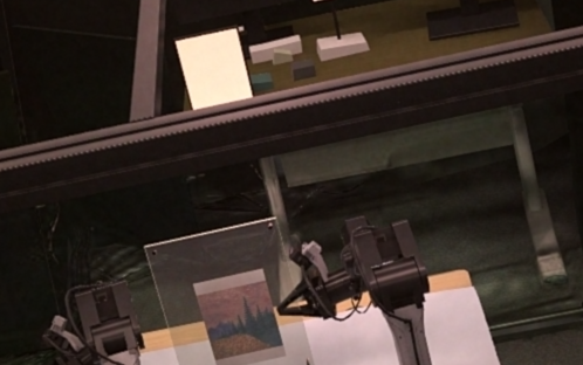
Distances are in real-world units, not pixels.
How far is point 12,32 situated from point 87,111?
32.3 cm

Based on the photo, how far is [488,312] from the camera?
12.938 feet

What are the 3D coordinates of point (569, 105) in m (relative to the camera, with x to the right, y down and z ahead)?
(0.708, -0.195, 3.714)

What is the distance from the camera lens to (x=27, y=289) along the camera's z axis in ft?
13.229

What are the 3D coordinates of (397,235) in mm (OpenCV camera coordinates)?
(168, 84, 2311)

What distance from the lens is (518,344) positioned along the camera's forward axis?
379.2 centimetres

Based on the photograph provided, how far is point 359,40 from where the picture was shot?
388.6cm

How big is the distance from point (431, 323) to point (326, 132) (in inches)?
66.31

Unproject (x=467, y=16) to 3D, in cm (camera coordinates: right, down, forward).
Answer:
(47.3, -44.4, 391.2)

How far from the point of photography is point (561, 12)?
3592mm

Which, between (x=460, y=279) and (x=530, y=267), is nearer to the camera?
(x=460, y=279)

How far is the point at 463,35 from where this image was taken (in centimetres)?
383.7

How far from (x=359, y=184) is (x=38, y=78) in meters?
1.051

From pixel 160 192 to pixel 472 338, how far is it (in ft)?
5.785

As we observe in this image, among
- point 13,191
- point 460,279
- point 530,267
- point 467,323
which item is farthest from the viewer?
point 530,267

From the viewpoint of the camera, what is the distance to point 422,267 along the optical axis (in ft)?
7.476

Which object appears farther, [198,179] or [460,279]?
[198,179]

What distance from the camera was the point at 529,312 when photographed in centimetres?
390.5

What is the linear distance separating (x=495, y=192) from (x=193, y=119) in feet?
11.053

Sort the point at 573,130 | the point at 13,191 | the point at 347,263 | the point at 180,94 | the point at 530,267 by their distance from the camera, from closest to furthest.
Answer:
1. the point at 13,191
2. the point at 347,263
3. the point at 573,130
4. the point at 530,267
5. the point at 180,94

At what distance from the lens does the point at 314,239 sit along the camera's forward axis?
447.7 centimetres

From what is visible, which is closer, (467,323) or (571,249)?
(467,323)

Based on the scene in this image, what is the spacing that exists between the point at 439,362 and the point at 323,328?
28.0 centimetres
